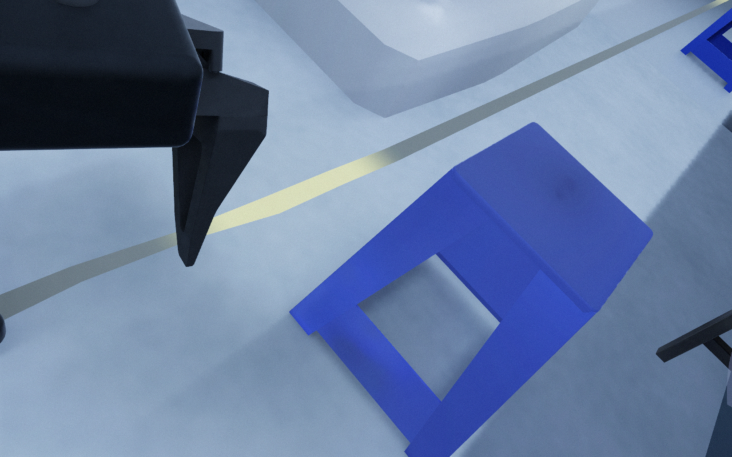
camera to pixel (542, 173) distance pls
Report lengths in millimeters. Return JSON.

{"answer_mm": 789}

What distance separates the blue stool at (543, 240) from the camera? Report lengths in millimeters. Return JSON.

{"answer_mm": 692}

How distant is pixel (486, 352) from the blue stool at (543, 240)? Report lengths in millimeters. Return JSON.

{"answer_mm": 188}

Measure how far pixel (496, 202) and pixel (346, 361) are from each other. Report lengths in millimeters. Return JSON.

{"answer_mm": 422}

What's the depth of pixel (427, 21) in this frame? Report lengths in millimeters. Return JSON.

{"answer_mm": 1395}

Please determine whether pixel (532, 276) is closer to the camera than pixel (77, 59). Return JSON.

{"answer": false}

